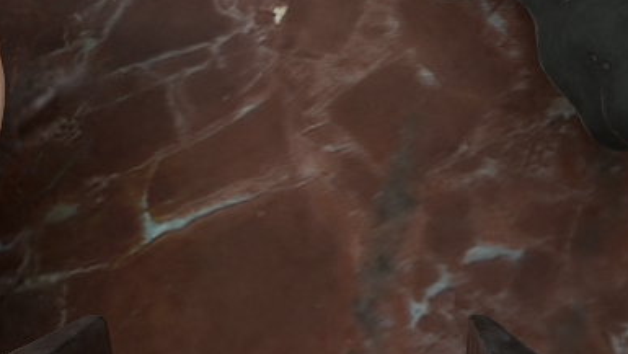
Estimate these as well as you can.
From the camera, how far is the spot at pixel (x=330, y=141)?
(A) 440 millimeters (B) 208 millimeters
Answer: (B) 208 millimeters
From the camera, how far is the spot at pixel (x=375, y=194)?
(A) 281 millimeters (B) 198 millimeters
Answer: (B) 198 millimeters
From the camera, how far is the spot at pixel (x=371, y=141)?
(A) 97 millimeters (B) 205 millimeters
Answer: (B) 205 millimeters
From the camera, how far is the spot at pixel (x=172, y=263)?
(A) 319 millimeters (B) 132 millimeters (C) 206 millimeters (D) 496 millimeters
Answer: (C) 206 millimeters
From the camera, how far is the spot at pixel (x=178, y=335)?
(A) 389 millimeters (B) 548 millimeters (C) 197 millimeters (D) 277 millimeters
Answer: (C) 197 millimeters
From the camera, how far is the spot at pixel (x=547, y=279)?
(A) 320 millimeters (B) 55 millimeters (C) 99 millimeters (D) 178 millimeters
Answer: (D) 178 millimeters
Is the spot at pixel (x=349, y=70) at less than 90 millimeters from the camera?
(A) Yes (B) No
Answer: (B) No
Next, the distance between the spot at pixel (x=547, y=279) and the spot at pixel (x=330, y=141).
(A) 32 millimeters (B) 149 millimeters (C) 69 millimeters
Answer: (C) 69 millimeters
